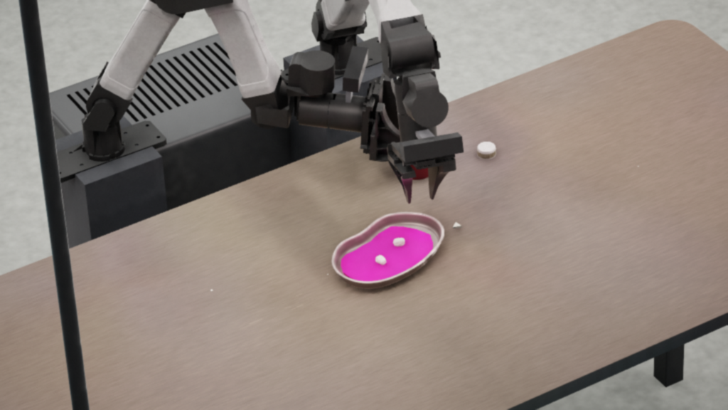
which of the kidney shaped tray located at [431, 223] and point [33, 153] does the camera see from farther away Answer: Point [33, 153]
I need to know if point [667, 290] is closer than 9.2 metres to the camera. Yes or no? Answer: Yes
distance point [587, 30] and the kidney shaped tray located at [431, 223] Answer: 1.86 metres
depth of point [119, 220] Answer: 4.75 metres
Need depth of point [102, 226] from the camera. Answer: 4.74 metres
what depth is point [587, 30] at Answer: 6.31 metres
